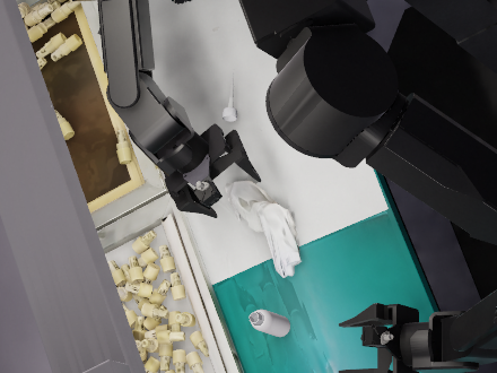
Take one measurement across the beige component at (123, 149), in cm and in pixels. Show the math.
Physical size ≈ 5.2 cm
Endpoints: (119, 130), (126, 163)
Apparent size = sqrt((126 - 119)^2 + (163 - 130)^2) = 34 px
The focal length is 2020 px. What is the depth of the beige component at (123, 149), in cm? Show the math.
Depth = focal length * physical size / apparent size = 2020 * 5.2 / 34 = 308.9 cm
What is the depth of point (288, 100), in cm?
229.6
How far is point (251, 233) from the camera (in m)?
2.947
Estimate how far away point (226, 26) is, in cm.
303.3
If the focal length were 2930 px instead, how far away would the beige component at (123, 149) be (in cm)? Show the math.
Depth = focal length * physical size / apparent size = 2930 * 5.2 / 34 = 448.1 cm
